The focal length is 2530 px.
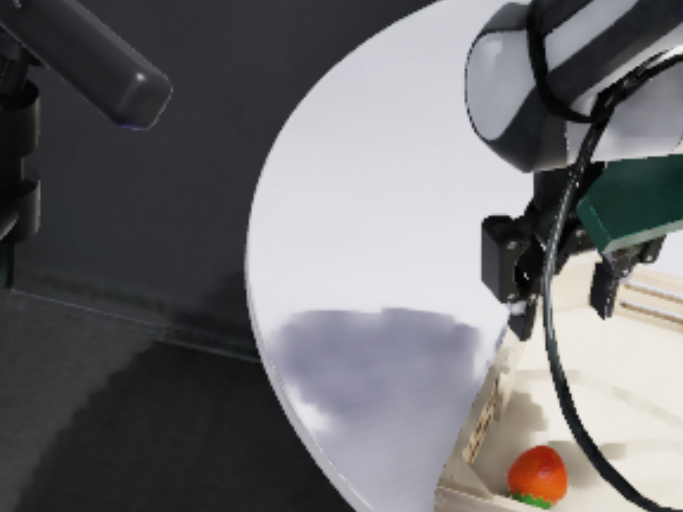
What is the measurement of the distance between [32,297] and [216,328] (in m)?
0.238

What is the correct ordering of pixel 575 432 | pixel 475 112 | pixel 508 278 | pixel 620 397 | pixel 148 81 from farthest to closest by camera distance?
pixel 620 397 → pixel 508 278 → pixel 475 112 → pixel 575 432 → pixel 148 81

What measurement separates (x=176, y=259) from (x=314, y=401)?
1.133 m

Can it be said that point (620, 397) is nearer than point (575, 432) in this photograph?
No

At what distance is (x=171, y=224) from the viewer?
2998 millimetres

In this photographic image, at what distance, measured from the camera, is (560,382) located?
4.474 feet

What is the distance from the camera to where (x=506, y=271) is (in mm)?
1667

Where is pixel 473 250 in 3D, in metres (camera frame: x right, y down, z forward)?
(0.108, -0.005, 2.075)

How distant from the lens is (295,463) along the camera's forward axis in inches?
116.03

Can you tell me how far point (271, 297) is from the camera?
2.006 m

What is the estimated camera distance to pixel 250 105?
2863mm

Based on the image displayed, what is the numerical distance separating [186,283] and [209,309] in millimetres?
45

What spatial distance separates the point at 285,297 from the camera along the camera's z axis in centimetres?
200.8

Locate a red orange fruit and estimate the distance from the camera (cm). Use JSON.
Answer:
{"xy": [525, 475], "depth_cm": 181.8}

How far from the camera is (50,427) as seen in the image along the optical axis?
2955 millimetres

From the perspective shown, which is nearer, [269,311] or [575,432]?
[575,432]

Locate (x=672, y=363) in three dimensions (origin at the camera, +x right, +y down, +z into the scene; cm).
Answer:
(25.7, 8.4, 197.9)

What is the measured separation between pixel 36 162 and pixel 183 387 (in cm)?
32.3
